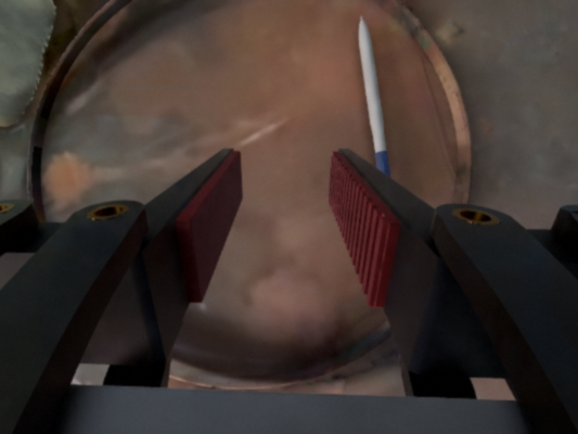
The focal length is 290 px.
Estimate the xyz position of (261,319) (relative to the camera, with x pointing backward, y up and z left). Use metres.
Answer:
(-0.185, -0.066, 0.018)

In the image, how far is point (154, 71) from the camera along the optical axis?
20.0 centimetres

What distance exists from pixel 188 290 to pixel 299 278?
130mm

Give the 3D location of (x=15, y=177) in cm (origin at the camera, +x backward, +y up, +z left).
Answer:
(-20.4, 3.0, 20.7)

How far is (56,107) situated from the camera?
199 millimetres

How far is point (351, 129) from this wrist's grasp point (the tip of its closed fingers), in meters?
0.094

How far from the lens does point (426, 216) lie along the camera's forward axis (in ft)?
0.186

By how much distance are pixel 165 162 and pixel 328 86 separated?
124 millimetres

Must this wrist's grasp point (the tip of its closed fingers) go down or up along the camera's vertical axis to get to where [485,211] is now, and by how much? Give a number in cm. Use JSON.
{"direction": "down", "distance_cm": 1.6}

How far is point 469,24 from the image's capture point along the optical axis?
20.8cm

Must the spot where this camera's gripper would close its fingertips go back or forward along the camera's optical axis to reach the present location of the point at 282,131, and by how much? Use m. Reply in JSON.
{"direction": "forward", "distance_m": 0.072}

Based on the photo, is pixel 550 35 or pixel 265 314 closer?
pixel 265 314

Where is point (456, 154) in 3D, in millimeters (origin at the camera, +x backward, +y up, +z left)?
(-192, 40, -107)

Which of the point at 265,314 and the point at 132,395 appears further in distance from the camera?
the point at 265,314

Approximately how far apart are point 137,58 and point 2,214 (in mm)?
207

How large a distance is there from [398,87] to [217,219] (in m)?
0.174

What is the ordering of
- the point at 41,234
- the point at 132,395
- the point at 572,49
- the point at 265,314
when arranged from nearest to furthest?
the point at 132,395 < the point at 41,234 < the point at 265,314 < the point at 572,49

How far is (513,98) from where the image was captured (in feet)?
0.666

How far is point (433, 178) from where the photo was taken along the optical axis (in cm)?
19.1

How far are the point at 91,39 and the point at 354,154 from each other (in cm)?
22.3

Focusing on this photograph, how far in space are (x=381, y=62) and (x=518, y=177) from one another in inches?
4.68

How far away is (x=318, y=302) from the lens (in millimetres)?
185

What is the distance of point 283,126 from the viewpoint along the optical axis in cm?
19.5

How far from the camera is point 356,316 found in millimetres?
184

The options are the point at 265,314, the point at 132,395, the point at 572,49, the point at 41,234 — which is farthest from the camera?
the point at 572,49

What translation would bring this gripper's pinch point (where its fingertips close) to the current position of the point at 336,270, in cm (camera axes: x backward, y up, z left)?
(-6.5, -5.2, -3.2)

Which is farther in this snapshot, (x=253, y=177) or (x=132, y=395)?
(x=253, y=177)
